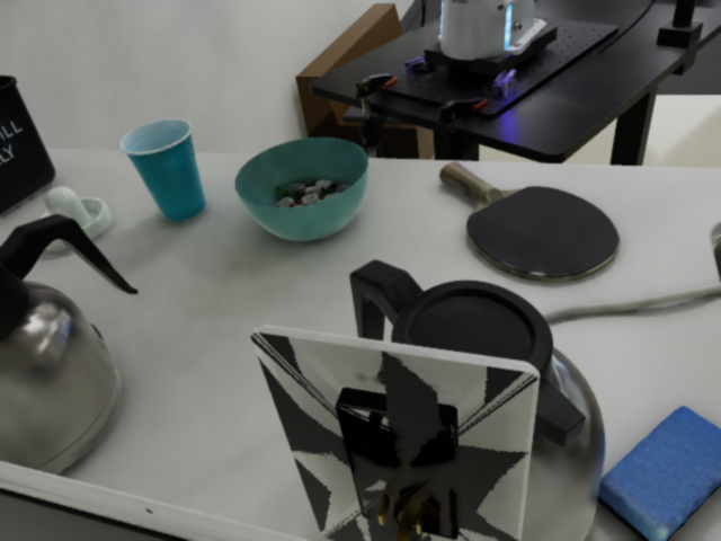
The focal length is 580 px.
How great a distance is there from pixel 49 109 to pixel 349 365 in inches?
50.63

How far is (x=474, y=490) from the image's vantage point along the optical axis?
0.571ft

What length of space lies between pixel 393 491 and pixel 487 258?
0.474 m

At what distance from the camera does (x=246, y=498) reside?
46.0 centimetres

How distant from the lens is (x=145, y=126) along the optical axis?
0.776 metres

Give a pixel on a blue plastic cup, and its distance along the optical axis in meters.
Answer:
(168, 147), 0.712 meters

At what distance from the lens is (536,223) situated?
2.174ft

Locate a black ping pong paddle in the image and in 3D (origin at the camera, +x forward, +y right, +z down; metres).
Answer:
(534, 244), at (0.637, 0.193, -0.029)

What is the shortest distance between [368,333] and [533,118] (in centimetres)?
66.8

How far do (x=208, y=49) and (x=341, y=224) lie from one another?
127.1cm

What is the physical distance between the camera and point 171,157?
0.726m

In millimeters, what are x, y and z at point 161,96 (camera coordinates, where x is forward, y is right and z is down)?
(1547, -535, -468)

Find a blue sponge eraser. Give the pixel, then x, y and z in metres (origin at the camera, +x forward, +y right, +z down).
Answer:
[662, 469], at (0.408, 0.214, 0.141)

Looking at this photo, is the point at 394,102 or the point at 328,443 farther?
the point at 394,102

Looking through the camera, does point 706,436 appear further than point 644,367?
No

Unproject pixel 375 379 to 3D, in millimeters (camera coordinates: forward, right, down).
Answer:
(163, 4, 31)

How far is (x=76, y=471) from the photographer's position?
502mm

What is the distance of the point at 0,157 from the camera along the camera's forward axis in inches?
33.22

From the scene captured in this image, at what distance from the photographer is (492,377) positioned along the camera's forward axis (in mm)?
138

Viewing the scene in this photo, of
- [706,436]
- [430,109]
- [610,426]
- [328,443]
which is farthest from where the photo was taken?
[430,109]

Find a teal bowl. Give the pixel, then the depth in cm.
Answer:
(260, 173), 77.6 cm
